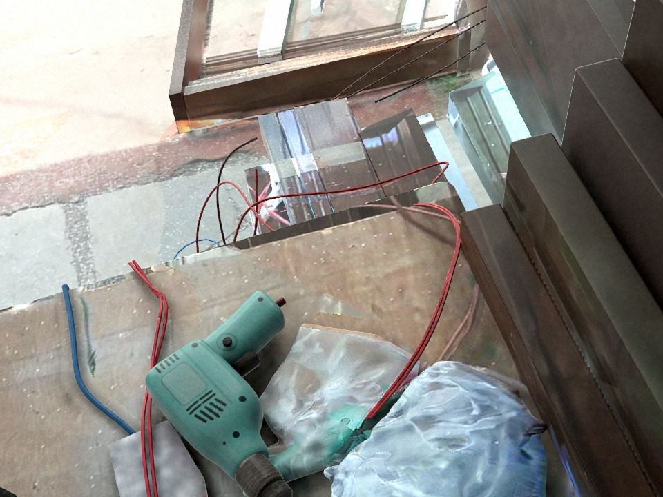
For this image, is the camera closer to pixel column 353, row 165 or not, when compared with the teal drill at pixel column 217, row 415? Return a boolean.
Answer:
false
Range to pixel column 322, row 460?
Answer:
32.2 in
Estimate how far from the lens the light grey sheet at pixel column 170, row 480 is.
Answer:
32.2 in
Which object lies further away from the lens, the blue cord at pixel column 125, row 424 or pixel column 179, row 230?
Answer:
pixel column 179, row 230
What's the depth of pixel column 88, row 384 in this frame?
Answer:
35.4 in
How far is pixel column 548, row 448 from where the picture was taken?
Answer:
32.5 in
Pixel column 463, row 309: less than 60 in from camera? Return a boolean.
Answer:
true
